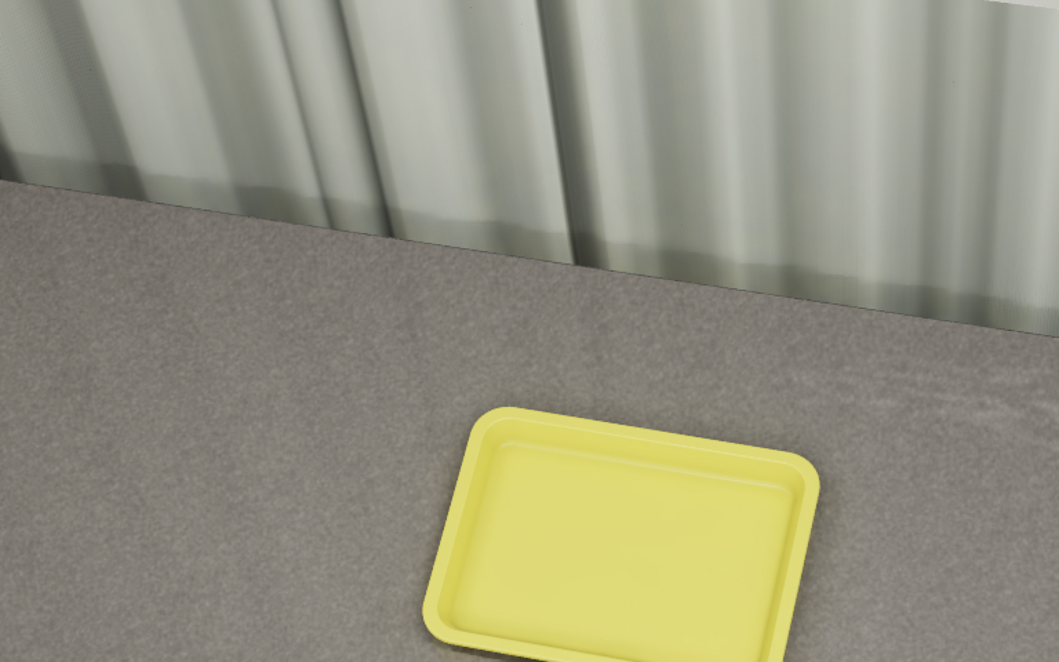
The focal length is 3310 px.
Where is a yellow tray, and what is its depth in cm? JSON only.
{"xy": [723, 564], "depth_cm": 366.4}
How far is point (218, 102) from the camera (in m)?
3.905
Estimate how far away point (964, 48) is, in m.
3.467
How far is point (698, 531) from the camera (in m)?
3.688
